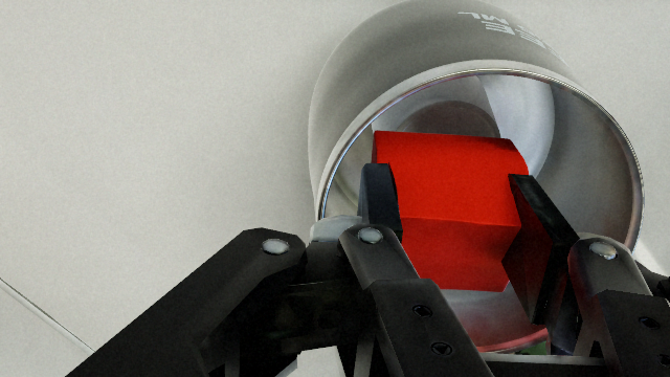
spatial distance the surface at <401, 262> to the surface at <71, 31> ... 19.3 centimetres
spatial distance the surface at <377, 127> to the surface at <92, 58> ... 11.9 centimetres
spatial distance the surface at <500, 161> to the surface at <153, 331> ... 10.9 centimetres
the surface at <153, 331> range from camera ... 9.5 centimetres
